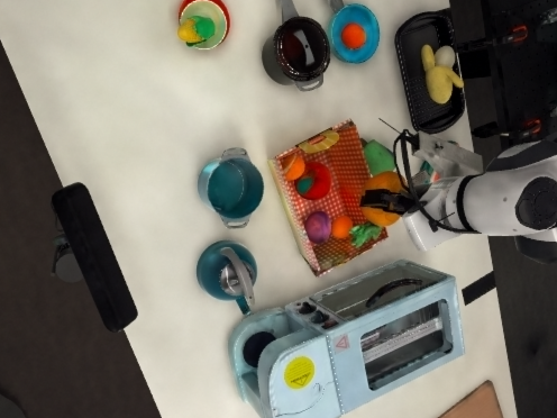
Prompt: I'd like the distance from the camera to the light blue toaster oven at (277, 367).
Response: Around 933 millimeters.

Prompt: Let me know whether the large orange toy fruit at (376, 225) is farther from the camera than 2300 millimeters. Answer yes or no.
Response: no

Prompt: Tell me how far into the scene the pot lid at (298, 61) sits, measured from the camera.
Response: Roughly 987 millimeters.

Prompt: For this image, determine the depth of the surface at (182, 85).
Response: Looks like 1004 millimeters.

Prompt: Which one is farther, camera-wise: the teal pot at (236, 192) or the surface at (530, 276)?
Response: That would be the surface at (530, 276).

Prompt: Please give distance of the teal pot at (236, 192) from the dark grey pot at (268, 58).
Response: 263 millimeters

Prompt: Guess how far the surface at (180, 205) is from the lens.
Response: Roughly 1033 millimeters from the viewpoint.

